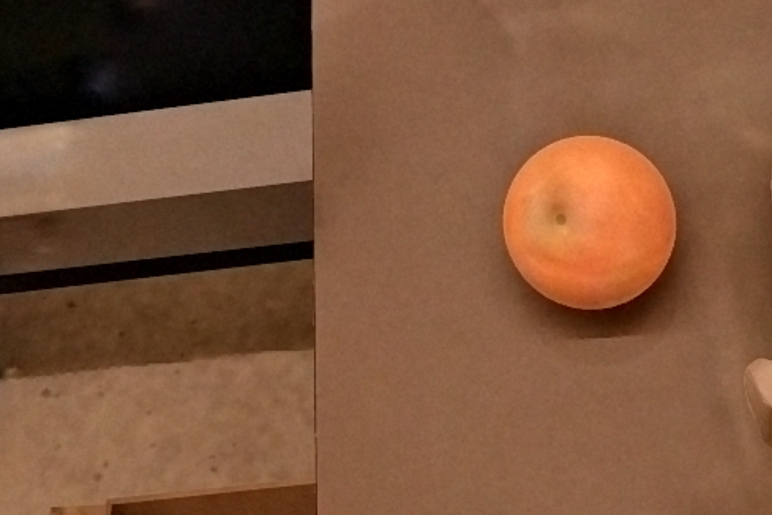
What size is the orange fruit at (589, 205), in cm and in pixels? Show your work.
Physical size ≈ 7.3 cm
Endpoints: (589, 136), (589, 309)
Apparent size = 309 − 136 = 173 px
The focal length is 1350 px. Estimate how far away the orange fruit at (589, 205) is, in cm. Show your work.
Distance from the camera = focal length × physical size ÷ apparent size = 1350 × 7.3 ÷ 173 = 57.0 cm
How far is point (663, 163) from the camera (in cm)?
63.5
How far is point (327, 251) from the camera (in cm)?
64.1
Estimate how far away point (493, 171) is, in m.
0.649
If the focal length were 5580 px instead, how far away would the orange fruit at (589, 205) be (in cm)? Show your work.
Distance from the camera = focal length × physical size ÷ apparent size = 5580 × 7.3 ÷ 173 = 235.5 cm
